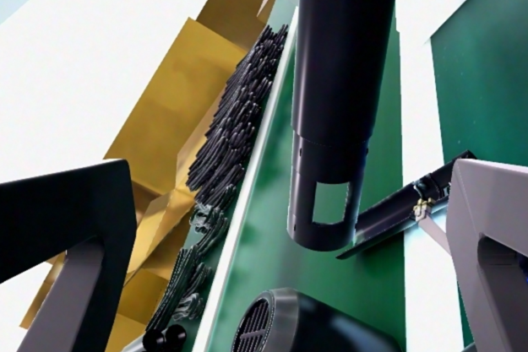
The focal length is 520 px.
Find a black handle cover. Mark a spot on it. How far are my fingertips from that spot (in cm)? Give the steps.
Where the fingertips would meet: at (291, 194), depth ≈ 8.8 cm
Black handle cover: at (337, 30), depth ≈ 18.1 cm
Forward = object depth - fingertip depth = 18.1 - 8.8 = 9.3 cm
Right of the fingertips ≈ 1.6 cm
Down from the fingertips ≈ -4.7 cm
Distance = √(forward² + right² + down²) = √(9.3² + 1.6² + (-4.7)²) = 10.5 cm
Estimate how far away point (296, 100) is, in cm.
20.7
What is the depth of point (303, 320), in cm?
32.0
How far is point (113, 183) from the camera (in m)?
0.078
